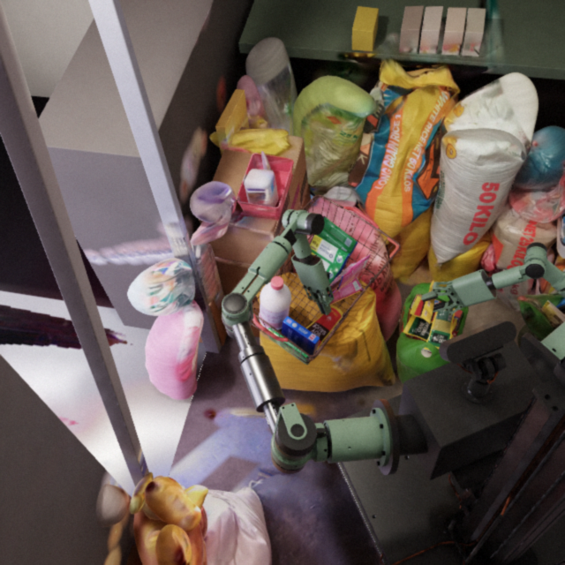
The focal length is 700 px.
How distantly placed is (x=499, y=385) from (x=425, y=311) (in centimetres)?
58.6

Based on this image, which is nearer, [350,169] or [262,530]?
[262,530]

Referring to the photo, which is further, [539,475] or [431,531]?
[431,531]

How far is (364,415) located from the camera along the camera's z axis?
2.04m

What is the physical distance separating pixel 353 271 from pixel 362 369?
1.157 ft

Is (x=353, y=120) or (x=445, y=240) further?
(x=445, y=240)

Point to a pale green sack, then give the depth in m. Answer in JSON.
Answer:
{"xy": [315, 116], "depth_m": 2.245}

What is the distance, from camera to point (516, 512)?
4.725ft

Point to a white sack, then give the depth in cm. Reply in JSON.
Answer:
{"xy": [477, 137], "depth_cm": 210.8}

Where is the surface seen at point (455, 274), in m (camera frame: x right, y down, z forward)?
(0.631, -0.031, 2.551)

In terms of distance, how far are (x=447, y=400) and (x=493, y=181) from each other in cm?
89.7

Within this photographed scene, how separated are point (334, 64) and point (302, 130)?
12.66 inches

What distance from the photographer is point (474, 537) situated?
175.5cm

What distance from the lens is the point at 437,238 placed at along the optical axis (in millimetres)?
2443

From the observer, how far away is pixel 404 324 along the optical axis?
2.33 meters

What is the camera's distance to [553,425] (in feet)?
3.68

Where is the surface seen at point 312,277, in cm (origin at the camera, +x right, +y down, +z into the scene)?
(8.6, -1.4, 196.1)

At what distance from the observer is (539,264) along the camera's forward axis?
1.91 m

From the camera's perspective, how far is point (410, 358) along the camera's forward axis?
2.25m
